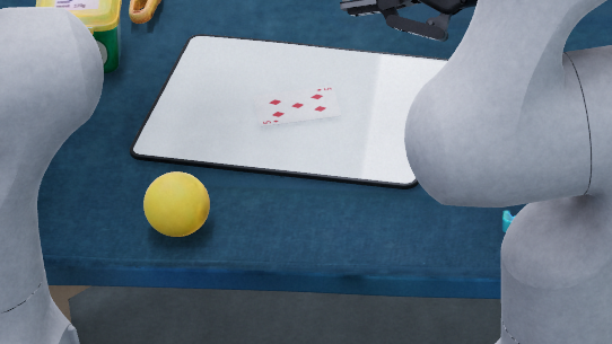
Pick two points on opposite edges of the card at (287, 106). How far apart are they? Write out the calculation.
Physical size ≈ 8.5 cm
Opposite edges: (256, 111), (337, 100)
Size in pixels = √((337 - 256)² + (111 - 100)²) = 82 px
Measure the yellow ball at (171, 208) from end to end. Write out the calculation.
Physical size ≈ 6.3 cm
Opposite edges: (153, 227), (199, 181)
Size in pixels = √((199 - 153)² + (227 - 181)²) = 65 px
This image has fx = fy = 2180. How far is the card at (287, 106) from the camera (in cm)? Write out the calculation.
Depth = focal length × physical size / size in pixels = 2180 × 8.5 / 82 = 226.0 cm
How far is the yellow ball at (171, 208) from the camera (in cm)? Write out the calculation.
Depth = focal length × physical size / size in pixels = 2180 × 6.3 / 65 = 211.3 cm
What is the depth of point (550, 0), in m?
1.574
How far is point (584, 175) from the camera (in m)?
1.625
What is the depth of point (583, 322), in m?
1.717
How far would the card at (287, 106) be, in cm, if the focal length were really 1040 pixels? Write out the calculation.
Depth = focal length × physical size / size in pixels = 1040 × 8.5 / 82 = 107.8 cm
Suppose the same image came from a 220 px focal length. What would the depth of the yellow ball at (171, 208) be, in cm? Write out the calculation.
Depth = focal length × physical size / size in pixels = 220 × 6.3 / 65 = 21.3 cm
